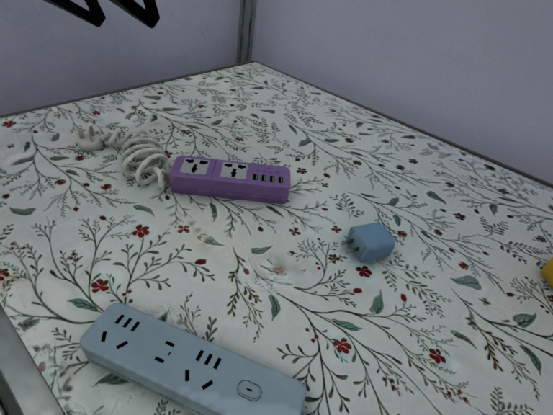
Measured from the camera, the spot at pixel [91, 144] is 0.47 metres away.
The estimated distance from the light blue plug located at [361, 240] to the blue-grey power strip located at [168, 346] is 0.22 metres.
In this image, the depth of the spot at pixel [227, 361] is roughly 0.25 metres.
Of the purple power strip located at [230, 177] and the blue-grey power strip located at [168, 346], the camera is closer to the blue-grey power strip.
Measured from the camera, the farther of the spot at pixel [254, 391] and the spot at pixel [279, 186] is the spot at pixel [279, 186].
